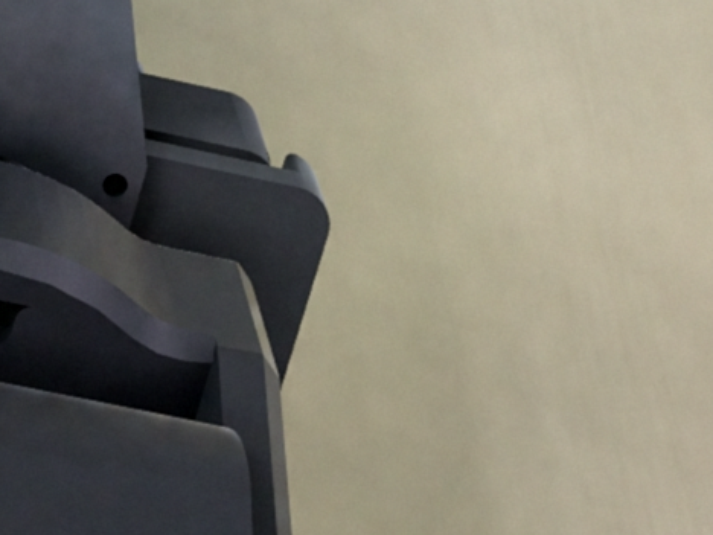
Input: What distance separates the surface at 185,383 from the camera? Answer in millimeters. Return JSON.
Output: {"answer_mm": 584}
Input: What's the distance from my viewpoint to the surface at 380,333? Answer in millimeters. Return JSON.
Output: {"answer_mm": 769}
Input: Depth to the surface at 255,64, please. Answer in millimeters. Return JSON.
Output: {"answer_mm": 779}
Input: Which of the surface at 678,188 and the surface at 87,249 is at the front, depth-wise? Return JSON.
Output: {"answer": "surface at 87,249"}
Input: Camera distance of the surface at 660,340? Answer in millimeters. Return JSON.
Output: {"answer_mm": 783}
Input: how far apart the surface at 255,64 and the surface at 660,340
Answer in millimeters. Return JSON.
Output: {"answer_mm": 82}
